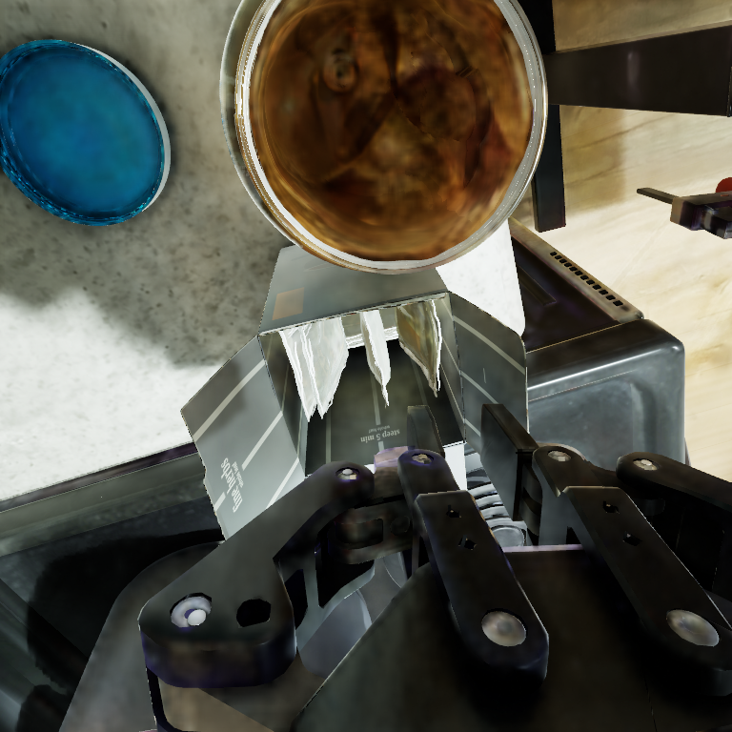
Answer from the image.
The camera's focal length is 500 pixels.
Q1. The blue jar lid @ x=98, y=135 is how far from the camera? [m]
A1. 0.291 meters, roughly.

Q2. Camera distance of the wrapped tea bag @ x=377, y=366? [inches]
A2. 10.5 inches or so.

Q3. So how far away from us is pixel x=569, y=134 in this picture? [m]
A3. 1.124 meters from the camera.

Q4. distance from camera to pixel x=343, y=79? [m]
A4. 0.215 meters, roughly.

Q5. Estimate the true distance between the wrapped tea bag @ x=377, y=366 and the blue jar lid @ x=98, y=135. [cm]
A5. That's roughly 21.1 centimeters.

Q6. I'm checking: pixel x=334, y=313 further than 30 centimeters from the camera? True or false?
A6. False

